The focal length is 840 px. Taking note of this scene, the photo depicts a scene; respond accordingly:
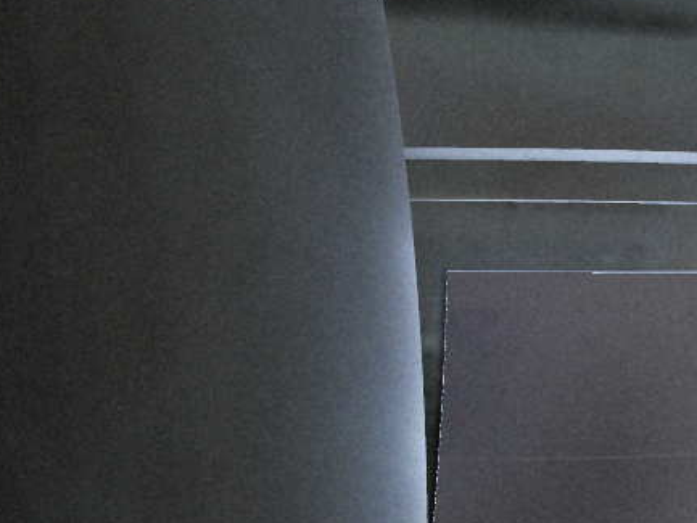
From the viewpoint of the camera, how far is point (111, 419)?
2.32 inches

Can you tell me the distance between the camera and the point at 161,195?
64 mm

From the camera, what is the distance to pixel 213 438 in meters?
0.068

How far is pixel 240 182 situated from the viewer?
7.3 cm

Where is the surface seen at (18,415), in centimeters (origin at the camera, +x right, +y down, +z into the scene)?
(-2.2, 1.1, 5.4)

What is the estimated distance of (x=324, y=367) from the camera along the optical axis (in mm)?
86

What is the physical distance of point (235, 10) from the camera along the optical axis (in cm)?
7.4

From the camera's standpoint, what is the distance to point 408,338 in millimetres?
131

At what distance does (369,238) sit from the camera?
10.5 cm

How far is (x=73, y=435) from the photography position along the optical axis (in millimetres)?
56
